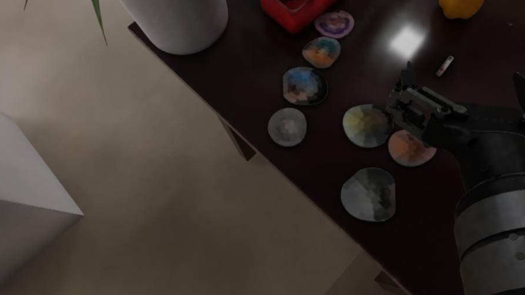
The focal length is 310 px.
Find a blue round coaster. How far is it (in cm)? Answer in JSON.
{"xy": [295, 84], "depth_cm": 50.9}
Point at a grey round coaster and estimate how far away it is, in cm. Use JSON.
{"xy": [377, 197], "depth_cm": 44.6}
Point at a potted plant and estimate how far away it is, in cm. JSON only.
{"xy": [184, 17], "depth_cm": 45.8}
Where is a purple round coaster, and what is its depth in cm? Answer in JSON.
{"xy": [345, 24], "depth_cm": 53.9}
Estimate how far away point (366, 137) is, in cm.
47.4
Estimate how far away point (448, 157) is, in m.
0.46
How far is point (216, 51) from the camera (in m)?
0.54
